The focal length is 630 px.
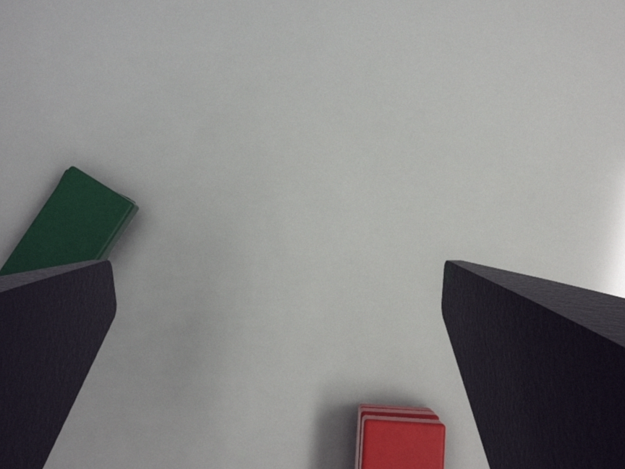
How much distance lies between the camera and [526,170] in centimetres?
19.1

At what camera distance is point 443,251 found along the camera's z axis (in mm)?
188

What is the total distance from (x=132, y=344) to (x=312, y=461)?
0.204 feet

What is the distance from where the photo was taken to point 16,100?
193 millimetres

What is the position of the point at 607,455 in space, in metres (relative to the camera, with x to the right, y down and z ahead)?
(0.025, 0.019, 0.054)

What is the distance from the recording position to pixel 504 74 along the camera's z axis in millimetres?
194

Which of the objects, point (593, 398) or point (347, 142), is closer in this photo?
point (593, 398)

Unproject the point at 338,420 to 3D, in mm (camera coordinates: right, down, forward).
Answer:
(8, 54, 183)

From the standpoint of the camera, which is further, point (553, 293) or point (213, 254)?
point (213, 254)

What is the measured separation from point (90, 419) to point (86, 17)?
122 millimetres

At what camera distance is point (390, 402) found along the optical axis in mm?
184

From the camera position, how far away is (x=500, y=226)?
18.9 centimetres

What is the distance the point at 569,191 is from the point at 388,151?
0.06 meters

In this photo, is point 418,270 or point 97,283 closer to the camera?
point 97,283

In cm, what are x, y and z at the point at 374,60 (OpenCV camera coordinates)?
(1.9, -5.4, 19.4)

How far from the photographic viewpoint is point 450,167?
0.626 feet

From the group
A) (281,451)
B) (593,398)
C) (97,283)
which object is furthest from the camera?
(281,451)

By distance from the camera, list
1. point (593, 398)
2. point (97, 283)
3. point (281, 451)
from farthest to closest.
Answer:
1. point (281, 451)
2. point (97, 283)
3. point (593, 398)

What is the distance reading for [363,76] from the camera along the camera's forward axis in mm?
194

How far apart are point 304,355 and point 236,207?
1.91 inches

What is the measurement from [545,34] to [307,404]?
0.442 feet

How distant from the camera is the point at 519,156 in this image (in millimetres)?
191

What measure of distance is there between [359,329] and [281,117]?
6.8cm
